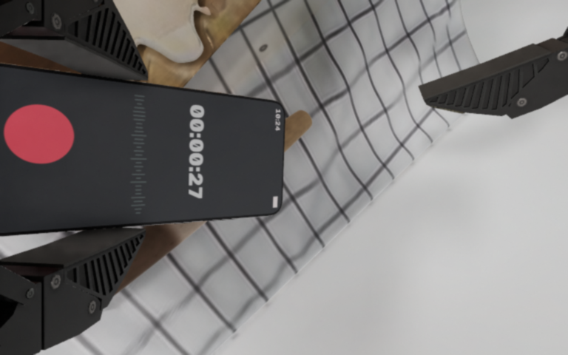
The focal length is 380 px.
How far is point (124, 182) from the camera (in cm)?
19.1
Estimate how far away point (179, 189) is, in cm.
20.8
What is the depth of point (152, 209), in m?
0.200
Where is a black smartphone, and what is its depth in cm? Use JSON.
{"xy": [214, 168], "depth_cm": 21.9}
